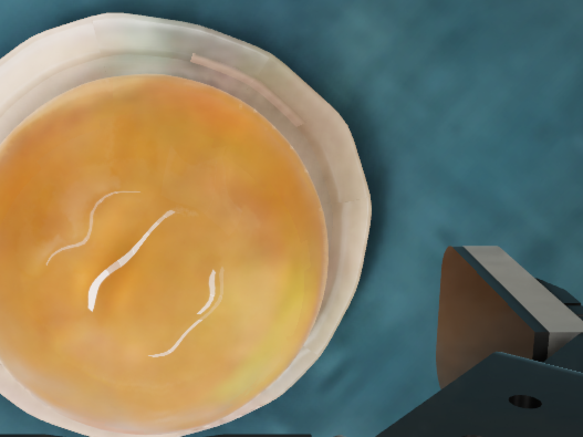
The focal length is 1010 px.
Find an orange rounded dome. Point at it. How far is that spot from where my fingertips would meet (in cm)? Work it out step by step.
Where the fingertips would meet: at (148, 297), depth ≈ 15.5 cm
Orange rounded dome: at (178, 301), depth ≈ 17.6 cm
Forward = object depth − fingertip depth = 17.6 − 15.5 = 2.1 cm
Right of the fingertips ≈ 0.5 cm
Down from the fingertips ≈ 0.3 cm
Total distance = √(forward² + right² + down²) = √(2.1² + 0.5² + 0.3²) = 2.2 cm
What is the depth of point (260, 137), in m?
0.185
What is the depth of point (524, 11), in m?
0.208
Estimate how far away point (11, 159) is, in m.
0.185
